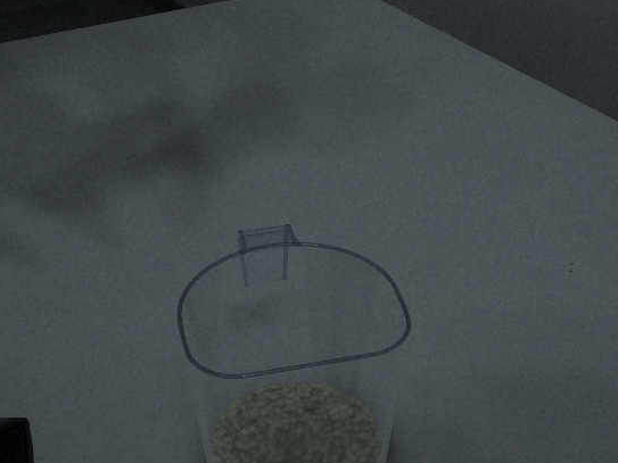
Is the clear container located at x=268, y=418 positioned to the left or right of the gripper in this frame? left
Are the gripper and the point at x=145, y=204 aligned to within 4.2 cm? no
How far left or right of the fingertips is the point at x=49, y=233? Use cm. 14.2 left
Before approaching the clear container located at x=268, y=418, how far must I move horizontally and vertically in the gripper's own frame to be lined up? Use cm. 1.8 left / 4.0 down
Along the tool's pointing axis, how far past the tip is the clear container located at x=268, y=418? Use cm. 9.9
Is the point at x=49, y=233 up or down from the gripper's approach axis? down
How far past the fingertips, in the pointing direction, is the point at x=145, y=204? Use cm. 31.5
